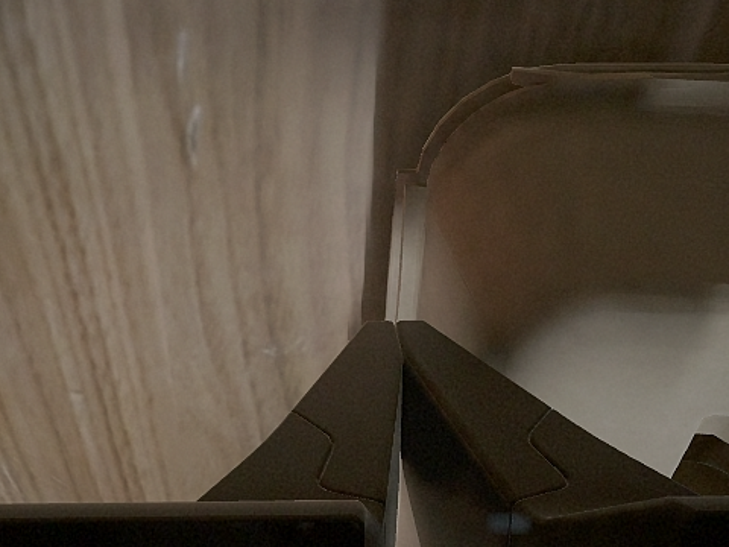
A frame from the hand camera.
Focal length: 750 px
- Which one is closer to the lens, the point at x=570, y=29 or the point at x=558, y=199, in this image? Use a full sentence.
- Depth-wise, of the point at x=570, y=29 and the point at x=558, y=199, the nearer is the point at x=558, y=199.
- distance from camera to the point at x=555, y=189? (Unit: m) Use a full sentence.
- As far as I can tell, the point at x=555, y=189 is 0.099 m from the camera.
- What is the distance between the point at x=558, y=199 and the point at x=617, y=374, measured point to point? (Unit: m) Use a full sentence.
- As the crow flies, the point at x=558, y=199 to the point at x=617, y=374 is 0.023 m.
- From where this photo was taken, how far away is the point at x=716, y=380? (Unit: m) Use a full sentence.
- Relative to the camera, the point at x=716, y=380 sits at a depth of 0.096 m.
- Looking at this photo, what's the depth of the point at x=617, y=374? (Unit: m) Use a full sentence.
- In this image, the depth of the point at x=617, y=374 is roughly 0.097 m.
